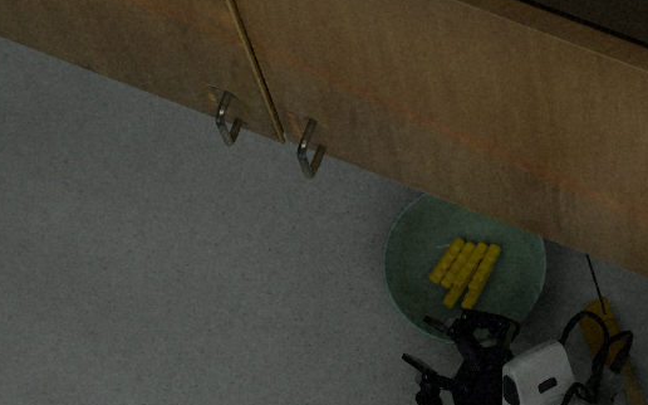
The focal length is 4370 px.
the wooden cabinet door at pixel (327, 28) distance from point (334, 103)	0.28 m
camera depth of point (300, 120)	3.89 m
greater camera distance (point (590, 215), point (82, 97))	point (82, 97)
